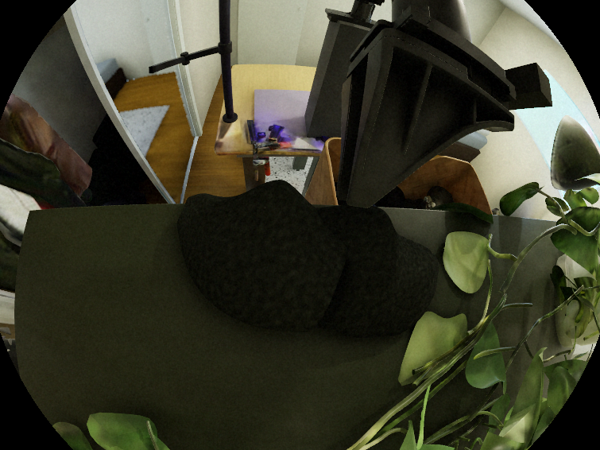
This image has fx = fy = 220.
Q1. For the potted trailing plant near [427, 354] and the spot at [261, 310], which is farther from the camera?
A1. the potted trailing plant near [427, 354]

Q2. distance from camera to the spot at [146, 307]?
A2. 0.126 m

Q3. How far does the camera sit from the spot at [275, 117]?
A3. 0.865 m

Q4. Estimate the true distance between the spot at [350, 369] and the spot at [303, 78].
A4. 1.277 m

